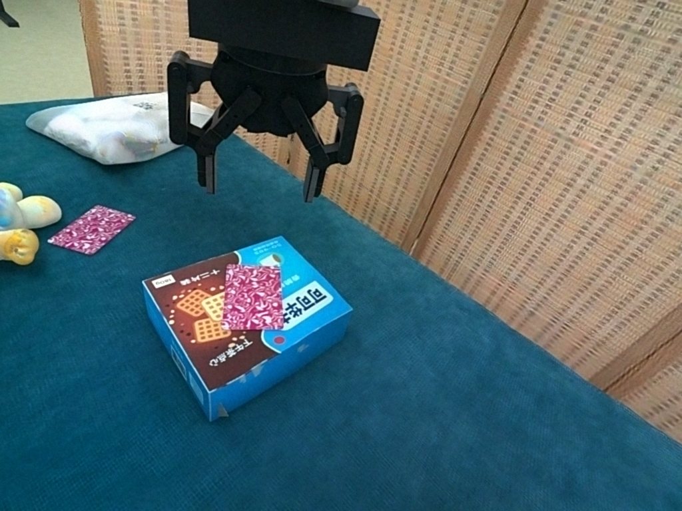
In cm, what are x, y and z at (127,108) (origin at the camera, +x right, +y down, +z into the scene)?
(-37.3, -25.7, 64.5)

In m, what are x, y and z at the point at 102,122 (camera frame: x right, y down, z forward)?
(-0.387, -0.215, 0.597)

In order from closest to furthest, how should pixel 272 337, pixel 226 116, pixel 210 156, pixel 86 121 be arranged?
pixel 226 116 → pixel 210 156 → pixel 272 337 → pixel 86 121

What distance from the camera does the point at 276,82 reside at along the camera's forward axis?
25.9cm

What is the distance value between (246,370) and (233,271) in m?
0.118

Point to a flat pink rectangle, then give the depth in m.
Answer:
[84, 235], 0.461 m

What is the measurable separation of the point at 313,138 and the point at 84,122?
51.1 centimetres

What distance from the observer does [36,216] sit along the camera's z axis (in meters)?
0.440

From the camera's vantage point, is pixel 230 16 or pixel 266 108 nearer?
pixel 230 16

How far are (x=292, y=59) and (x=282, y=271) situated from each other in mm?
236

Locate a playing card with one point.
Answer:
[263, 289]

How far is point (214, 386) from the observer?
301 mm

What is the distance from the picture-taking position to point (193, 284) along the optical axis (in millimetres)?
373

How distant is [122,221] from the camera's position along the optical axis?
0.495 metres

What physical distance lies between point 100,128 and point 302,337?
1.642 feet

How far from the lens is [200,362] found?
0.313 meters

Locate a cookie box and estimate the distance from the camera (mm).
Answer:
(228, 367), 316 mm

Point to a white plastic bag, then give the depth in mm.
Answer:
(134,116), 621 mm

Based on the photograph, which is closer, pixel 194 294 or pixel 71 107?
pixel 194 294

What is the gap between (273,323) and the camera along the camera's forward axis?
355 mm

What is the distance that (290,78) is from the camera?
10.18 inches
